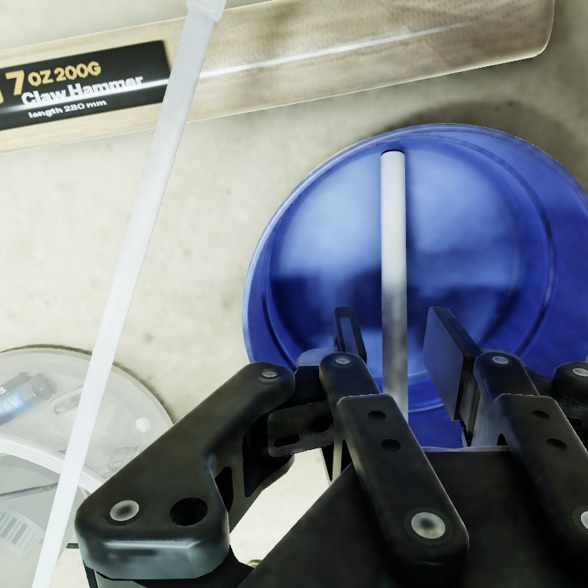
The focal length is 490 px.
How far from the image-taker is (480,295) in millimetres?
187

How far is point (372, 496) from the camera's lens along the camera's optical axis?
0.07 meters

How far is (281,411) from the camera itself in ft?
0.37

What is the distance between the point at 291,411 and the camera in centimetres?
11.5

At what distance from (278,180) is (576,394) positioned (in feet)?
0.38

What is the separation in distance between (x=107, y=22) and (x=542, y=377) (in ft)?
0.54

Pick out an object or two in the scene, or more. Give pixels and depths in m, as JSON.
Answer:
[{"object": "white pen", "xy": [395, 197], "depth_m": 0.161}]

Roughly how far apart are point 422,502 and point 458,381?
0.220 feet

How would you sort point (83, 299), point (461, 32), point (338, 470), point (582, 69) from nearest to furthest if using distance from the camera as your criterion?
1. point (338, 470)
2. point (461, 32)
3. point (582, 69)
4. point (83, 299)

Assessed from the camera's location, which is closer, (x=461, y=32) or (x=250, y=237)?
(x=461, y=32)

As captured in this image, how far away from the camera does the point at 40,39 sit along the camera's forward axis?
0.16 meters

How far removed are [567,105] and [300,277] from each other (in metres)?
0.11

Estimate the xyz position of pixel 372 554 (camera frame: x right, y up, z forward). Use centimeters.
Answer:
(1.2, -3.9, 7.1)

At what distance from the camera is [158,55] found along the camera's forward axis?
14.3cm

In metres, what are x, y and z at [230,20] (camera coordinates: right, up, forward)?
(-0.017, 0.075, 0.142)

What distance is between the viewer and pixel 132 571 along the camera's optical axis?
0.07 meters

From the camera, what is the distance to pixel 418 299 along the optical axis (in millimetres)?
187

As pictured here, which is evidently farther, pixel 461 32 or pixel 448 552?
pixel 461 32
